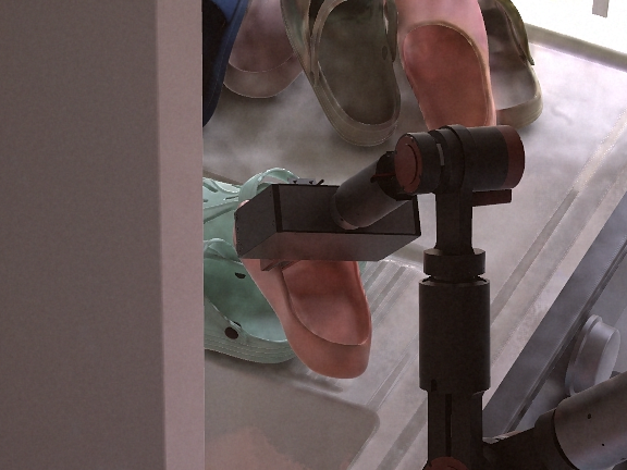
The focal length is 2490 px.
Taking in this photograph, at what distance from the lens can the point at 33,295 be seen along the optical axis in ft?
3.81

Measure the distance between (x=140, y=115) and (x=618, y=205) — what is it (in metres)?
1.80

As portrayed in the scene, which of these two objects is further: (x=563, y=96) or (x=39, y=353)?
(x=563, y=96)

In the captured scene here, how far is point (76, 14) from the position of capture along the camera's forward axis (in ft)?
3.43

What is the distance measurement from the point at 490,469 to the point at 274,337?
399 mm

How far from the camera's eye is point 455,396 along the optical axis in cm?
208.0

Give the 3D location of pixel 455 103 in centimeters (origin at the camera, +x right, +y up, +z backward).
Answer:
(15.3, 14.1, -268.6)

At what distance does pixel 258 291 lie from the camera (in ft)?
8.15

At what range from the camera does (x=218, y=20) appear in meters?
2.75

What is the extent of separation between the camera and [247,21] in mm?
2805

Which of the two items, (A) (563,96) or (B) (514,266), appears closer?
(B) (514,266)

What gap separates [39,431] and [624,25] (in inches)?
68.71

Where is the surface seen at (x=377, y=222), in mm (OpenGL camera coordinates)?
(56, 11, -2175)

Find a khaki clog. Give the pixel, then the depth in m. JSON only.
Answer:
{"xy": [354, 98], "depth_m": 2.696}

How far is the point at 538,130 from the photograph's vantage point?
8.935 feet

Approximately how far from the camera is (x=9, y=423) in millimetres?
1227

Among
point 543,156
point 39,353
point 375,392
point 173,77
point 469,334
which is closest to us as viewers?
point 173,77

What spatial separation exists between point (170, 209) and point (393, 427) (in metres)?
1.28
